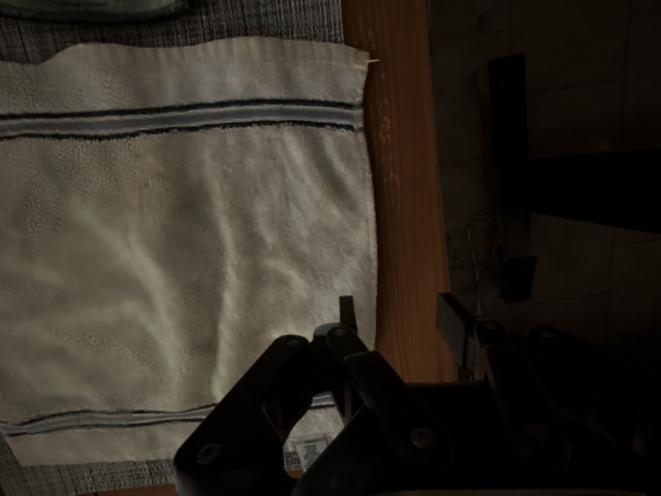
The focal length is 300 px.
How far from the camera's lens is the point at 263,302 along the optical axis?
23.5 centimetres

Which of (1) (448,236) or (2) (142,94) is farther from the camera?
(1) (448,236)

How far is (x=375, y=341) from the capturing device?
0.25m

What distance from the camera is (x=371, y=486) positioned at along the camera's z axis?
6.2cm

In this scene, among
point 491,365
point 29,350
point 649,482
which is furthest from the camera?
point 29,350

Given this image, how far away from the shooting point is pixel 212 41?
0.642ft

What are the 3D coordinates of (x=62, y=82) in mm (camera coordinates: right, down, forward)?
(-170, -106, 201)

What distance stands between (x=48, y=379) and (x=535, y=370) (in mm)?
329

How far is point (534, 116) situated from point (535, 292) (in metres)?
0.51

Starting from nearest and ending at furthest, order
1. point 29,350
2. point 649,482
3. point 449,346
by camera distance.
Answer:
1. point 649,482
2. point 449,346
3. point 29,350

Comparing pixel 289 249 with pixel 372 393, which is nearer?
pixel 372 393

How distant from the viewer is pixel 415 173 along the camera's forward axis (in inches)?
8.65

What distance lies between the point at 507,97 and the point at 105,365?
85.4cm

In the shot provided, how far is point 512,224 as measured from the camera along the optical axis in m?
0.75

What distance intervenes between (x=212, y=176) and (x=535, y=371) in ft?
0.69

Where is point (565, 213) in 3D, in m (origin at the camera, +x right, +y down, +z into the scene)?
(0.420, -0.062, 0.526)

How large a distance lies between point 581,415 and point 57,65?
32.3 cm

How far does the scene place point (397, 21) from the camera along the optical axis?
0.20 metres

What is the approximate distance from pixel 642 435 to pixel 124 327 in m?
0.29

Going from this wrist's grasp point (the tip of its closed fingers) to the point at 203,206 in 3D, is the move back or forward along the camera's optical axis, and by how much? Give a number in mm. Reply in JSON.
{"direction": "forward", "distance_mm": 52}

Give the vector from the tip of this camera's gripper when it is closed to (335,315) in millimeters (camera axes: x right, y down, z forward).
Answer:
(-31, 16, 58)

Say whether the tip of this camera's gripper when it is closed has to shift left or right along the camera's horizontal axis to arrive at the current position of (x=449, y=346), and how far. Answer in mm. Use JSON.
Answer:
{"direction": "right", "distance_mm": 22}

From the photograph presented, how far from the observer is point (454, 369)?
260 mm

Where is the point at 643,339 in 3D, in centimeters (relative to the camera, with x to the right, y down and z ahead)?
(101.1, 29.4, 94.0)

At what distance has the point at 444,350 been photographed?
253 mm

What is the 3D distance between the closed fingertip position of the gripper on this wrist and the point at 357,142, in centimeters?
11.5

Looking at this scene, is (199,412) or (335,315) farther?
(199,412)
